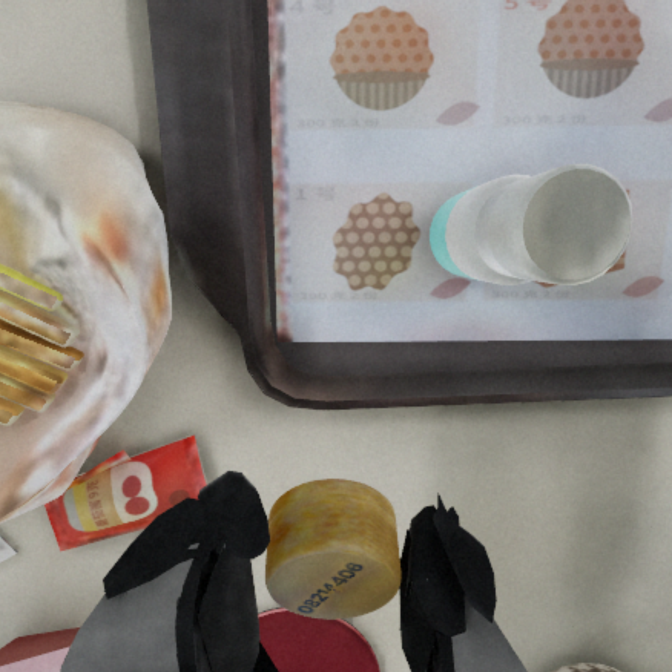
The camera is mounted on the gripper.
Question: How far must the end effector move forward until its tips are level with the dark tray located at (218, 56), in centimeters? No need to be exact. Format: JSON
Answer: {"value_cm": 16}

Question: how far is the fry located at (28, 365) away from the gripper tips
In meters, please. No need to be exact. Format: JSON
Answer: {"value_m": 0.16}

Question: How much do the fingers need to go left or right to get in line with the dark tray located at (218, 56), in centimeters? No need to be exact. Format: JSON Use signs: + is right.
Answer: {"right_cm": -4}

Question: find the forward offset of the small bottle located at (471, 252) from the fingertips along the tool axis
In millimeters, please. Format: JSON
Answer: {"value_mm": 91}

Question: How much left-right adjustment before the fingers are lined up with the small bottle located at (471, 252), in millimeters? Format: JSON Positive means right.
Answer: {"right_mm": 47}

